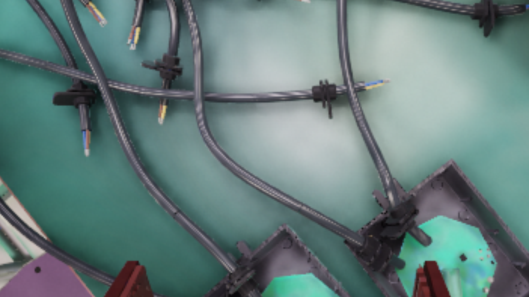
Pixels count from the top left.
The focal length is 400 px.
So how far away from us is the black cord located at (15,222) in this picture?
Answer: around 23.8 cm
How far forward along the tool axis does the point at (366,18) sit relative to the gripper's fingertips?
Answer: around 16.3 cm
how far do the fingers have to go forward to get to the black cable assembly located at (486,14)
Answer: around 14.8 cm
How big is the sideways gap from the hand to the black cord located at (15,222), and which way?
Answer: 16.8 cm to the left
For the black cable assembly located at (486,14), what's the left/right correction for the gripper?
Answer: 10.9 cm to the right
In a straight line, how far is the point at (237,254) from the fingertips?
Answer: around 10.7 cm
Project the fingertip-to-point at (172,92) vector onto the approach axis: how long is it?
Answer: around 12.4 cm
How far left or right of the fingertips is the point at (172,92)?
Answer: 7.4 cm to the left
